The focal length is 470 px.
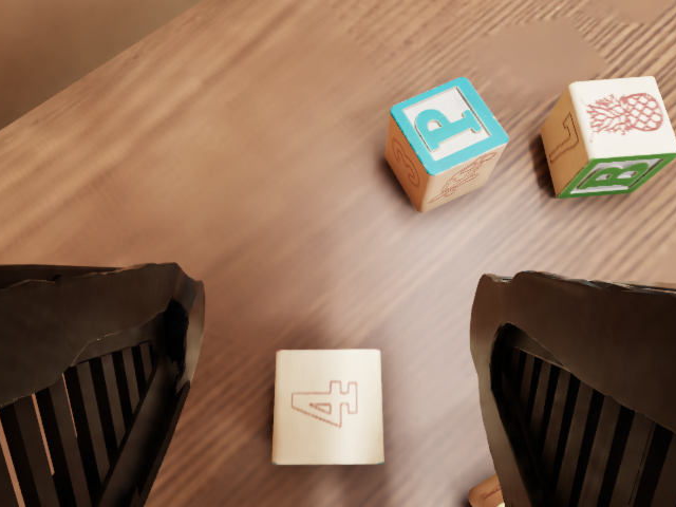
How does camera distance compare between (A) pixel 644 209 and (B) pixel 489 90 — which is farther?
(B) pixel 489 90

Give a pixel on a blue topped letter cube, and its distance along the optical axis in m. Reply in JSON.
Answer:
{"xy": [463, 146], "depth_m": 0.153}

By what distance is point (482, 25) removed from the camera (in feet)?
0.68

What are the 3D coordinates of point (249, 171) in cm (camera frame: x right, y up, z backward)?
(-3.5, 3.3, -18.6)

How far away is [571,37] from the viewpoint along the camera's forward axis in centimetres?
20.2

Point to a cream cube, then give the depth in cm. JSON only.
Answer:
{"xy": [306, 431], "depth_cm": 12.5}

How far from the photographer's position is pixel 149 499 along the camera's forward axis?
148 mm

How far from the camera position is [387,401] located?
0.15 m

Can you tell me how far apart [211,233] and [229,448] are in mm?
76

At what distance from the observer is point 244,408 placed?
156mm

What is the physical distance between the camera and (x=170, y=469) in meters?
0.15

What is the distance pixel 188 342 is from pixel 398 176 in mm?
123

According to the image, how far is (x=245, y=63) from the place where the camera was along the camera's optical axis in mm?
204

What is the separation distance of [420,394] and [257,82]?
14.3 cm

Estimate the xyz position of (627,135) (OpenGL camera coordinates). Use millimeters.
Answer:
(94, 38, -151)

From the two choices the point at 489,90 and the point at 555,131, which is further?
the point at 489,90

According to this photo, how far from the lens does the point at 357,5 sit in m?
0.21

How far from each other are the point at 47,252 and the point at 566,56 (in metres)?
0.23

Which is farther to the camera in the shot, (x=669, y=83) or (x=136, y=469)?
(x=669, y=83)
